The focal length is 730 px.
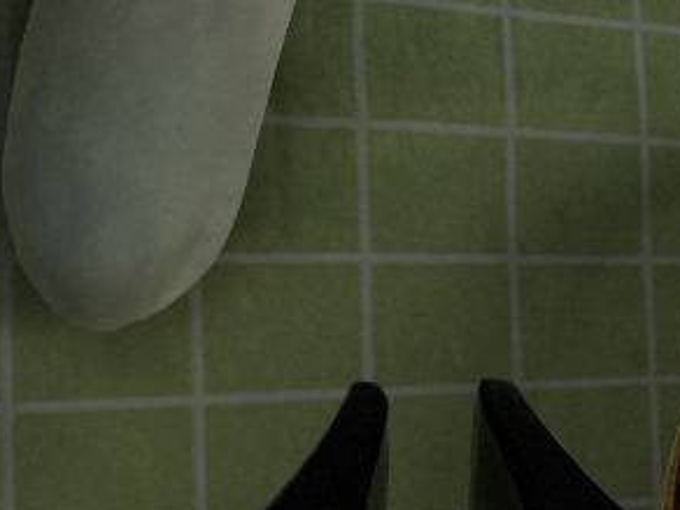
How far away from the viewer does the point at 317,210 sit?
8.40 inches

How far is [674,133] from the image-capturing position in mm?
238

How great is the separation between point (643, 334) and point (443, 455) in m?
0.078

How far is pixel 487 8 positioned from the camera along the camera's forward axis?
23.4 centimetres

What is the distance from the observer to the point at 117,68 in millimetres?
162

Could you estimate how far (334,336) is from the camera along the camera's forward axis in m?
0.209

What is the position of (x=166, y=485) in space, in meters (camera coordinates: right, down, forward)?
(-0.047, 0.063, 0.198)

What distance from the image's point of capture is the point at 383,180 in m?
0.218

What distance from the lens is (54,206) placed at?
0.162m

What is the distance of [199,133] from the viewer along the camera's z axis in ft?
0.549

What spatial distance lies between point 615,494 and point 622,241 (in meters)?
0.082

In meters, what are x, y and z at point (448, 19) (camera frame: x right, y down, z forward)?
(0.034, -0.071, 0.230)

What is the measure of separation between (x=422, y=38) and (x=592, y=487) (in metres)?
0.171

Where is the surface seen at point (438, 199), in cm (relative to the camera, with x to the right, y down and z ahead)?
(3.0, -1.6, 22.1)

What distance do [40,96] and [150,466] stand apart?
0.097m

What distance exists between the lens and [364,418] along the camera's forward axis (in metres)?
0.104

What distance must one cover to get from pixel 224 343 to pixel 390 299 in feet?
0.160

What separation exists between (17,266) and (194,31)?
3.21 inches
